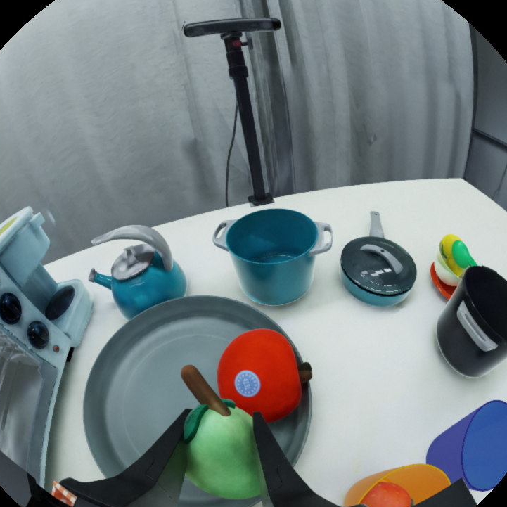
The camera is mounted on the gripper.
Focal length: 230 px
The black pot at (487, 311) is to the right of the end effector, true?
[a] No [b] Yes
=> b
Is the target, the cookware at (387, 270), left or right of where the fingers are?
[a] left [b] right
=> b
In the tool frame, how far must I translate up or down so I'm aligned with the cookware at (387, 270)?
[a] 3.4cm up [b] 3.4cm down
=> a
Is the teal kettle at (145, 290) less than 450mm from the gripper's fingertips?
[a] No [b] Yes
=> b
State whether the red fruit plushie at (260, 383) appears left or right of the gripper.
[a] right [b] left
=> a
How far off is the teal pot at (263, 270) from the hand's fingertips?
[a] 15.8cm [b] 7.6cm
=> a
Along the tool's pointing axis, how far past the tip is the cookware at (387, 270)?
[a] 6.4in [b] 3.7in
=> a
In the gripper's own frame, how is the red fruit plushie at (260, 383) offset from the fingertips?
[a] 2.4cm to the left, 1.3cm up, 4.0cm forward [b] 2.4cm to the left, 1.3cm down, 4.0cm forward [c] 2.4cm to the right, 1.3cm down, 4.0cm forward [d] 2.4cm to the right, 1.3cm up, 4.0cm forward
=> c
